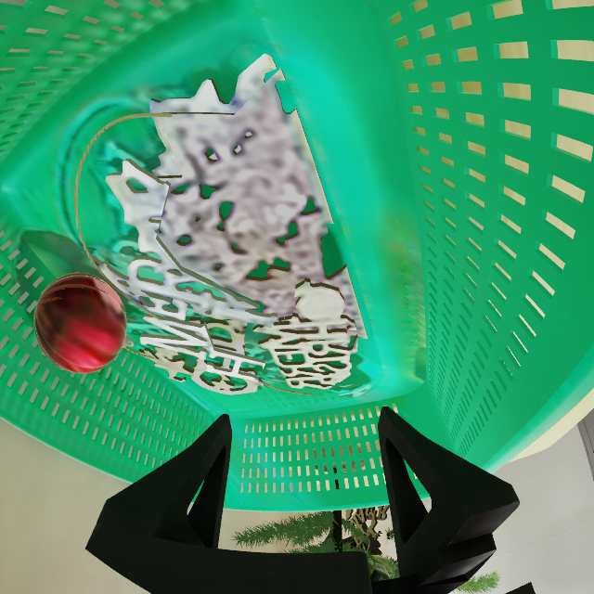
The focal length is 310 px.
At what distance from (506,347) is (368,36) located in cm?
11.1

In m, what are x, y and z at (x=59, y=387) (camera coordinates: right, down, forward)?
(-0.144, 0.055, 0.143)

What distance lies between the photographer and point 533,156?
42mm

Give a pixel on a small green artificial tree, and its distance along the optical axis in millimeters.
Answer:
[324, 521], 291 millimeters

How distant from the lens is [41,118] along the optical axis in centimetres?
8.3

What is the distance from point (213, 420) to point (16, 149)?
27.0 centimetres

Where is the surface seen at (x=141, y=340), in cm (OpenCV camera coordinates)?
(-10.2, 2.8, 18.3)

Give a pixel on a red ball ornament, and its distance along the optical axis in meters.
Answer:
[67,309], 0.114 meters

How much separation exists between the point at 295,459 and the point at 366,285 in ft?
0.591

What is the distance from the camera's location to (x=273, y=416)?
0.900ft

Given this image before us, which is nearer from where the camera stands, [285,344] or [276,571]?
[276,571]

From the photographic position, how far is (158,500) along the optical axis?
0.066m

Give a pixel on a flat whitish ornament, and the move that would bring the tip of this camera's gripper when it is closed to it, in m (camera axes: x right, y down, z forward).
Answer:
(248, 85), offset (-0.020, -0.128, -0.050)

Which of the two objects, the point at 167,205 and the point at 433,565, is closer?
the point at 433,565

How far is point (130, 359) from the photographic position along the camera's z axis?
201 mm

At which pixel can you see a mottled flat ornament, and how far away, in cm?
[256,194], 11.2 cm

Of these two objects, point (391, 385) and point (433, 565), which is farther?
point (391, 385)

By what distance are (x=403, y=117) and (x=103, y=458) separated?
250mm

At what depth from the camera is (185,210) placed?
0.118m

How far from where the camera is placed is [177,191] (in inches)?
4.48

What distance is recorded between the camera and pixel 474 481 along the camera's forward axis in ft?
0.219
